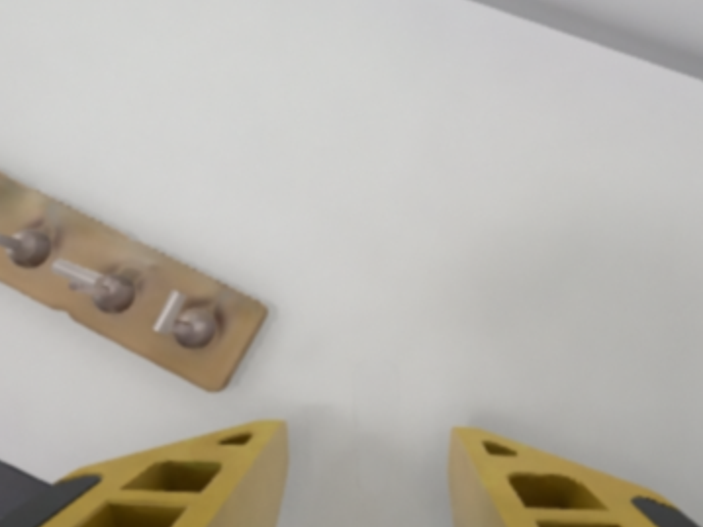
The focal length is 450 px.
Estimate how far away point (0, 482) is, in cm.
10.4
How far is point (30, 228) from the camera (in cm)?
11.2
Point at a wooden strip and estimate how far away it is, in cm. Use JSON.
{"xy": [132, 285], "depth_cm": 10.8}
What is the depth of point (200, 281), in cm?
10.9
